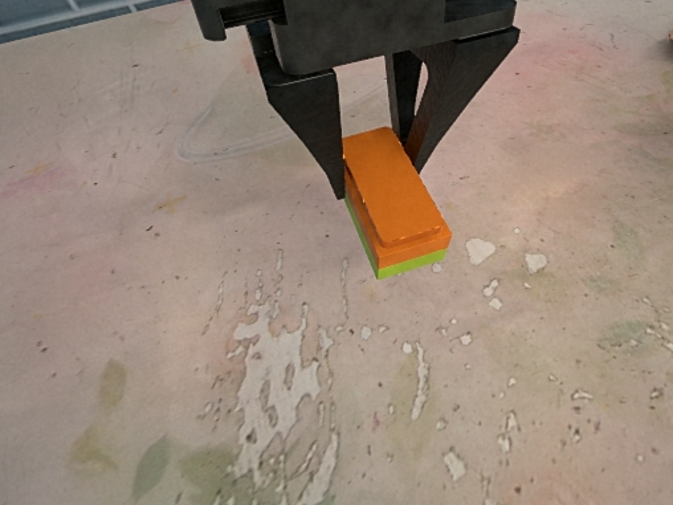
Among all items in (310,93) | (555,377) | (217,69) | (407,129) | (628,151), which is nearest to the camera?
(310,93)

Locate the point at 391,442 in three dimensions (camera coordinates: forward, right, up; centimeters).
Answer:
(20.8, 2.8, -9.6)

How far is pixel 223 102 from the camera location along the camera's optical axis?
357 millimetres

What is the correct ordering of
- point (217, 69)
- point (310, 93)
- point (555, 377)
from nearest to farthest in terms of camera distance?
point (310, 93), point (555, 377), point (217, 69)

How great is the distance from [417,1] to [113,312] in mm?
252

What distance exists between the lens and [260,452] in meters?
0.210

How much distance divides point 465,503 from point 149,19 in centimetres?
55.4

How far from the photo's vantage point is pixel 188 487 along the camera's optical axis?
205mm

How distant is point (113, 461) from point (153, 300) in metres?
0.090

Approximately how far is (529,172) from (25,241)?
0.380 m

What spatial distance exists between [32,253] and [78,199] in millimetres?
52

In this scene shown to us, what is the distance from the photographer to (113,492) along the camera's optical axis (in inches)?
8.12

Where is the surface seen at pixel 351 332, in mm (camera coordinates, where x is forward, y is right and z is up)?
(238, 9, -46)

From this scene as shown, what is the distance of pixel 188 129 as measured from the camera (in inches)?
13.45

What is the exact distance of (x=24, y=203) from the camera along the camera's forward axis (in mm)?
310

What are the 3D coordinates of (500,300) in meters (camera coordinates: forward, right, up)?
(0.241, 0.100, -0.028)

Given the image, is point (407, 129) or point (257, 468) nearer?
point (407, 129)

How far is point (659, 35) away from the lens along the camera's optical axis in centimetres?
36.3

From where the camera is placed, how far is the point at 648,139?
11.70 inches

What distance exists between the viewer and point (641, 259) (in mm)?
248

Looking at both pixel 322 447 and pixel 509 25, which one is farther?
pixel 322 447

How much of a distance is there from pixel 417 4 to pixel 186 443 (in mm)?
226

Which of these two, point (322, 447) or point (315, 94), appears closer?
point (315, 94)
